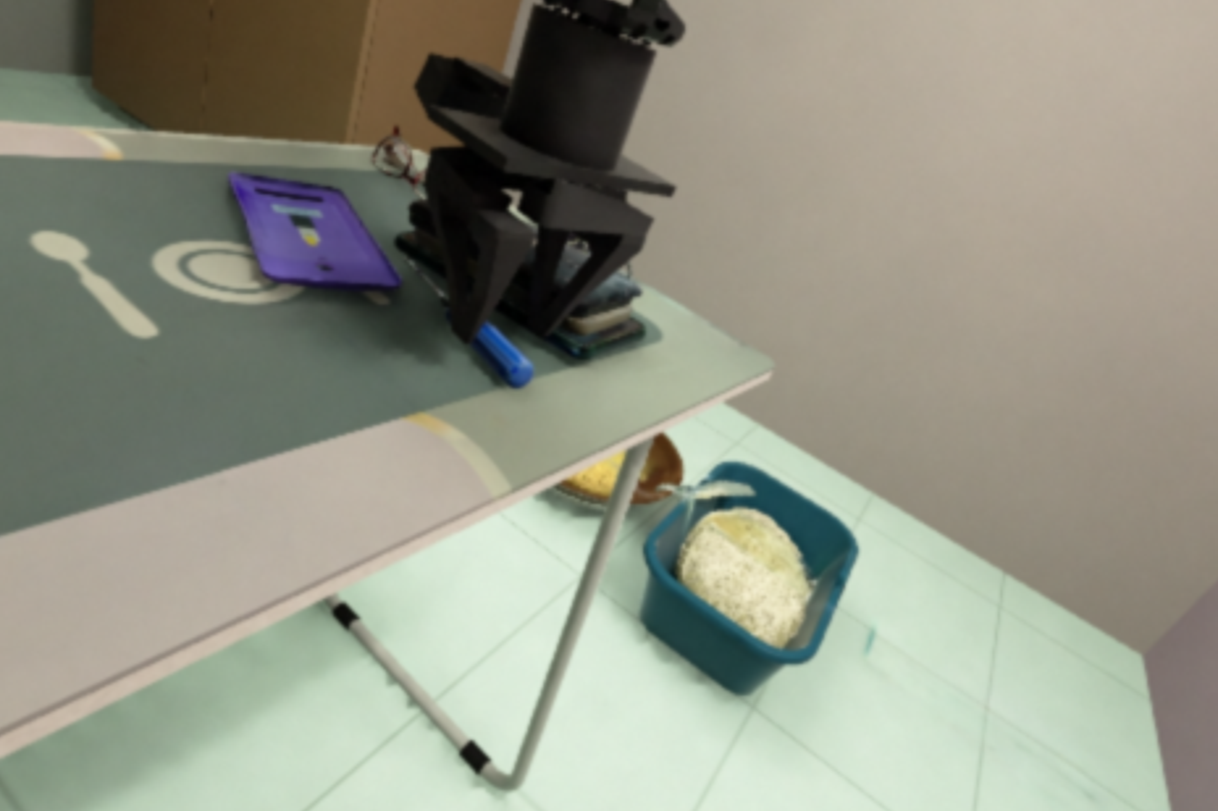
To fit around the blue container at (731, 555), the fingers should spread 263mm.
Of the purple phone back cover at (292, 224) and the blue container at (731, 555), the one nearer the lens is the purple phone back cover.
